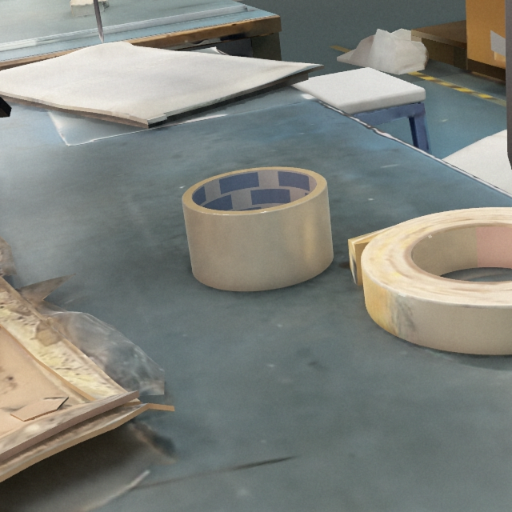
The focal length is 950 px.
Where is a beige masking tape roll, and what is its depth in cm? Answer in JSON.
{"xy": [397, 259], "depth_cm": 49.7}
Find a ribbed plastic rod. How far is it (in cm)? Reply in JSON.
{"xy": [174, 19], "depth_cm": 156.8}
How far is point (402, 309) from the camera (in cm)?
46.1
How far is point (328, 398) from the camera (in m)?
0.428
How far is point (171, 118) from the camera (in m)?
0.943
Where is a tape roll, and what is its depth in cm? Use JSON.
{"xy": [239, 254], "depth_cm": 53.5}
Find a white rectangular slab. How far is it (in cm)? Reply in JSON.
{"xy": [147, 89], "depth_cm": 101.1}
